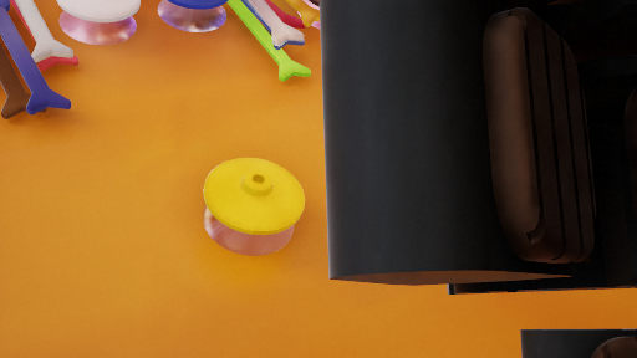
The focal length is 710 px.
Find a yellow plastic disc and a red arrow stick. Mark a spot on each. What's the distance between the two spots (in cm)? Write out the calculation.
Yellow plastic disc: pixel (253, 194), depth: about 16.7 cm
Red arrow stick: pixel (62, 60), depth: about 20.4 cm
Gap in the image plane: about 6.9 cm
Depth gap = 20.4 - 16.7 = 3.7 cm
Straight-line distance = sqrt(gap in the image plane^2 + depth gap^2) = sqrt(6.9^2 + 3.7^2) = 7.8 cm
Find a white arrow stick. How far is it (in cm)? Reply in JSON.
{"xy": [49, 45], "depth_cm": 20.2}
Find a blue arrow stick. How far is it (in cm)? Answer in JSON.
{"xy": [45, 100], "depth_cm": 18.6}
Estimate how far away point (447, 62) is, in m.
0.04
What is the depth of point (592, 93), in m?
0.07
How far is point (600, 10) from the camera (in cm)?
6.6
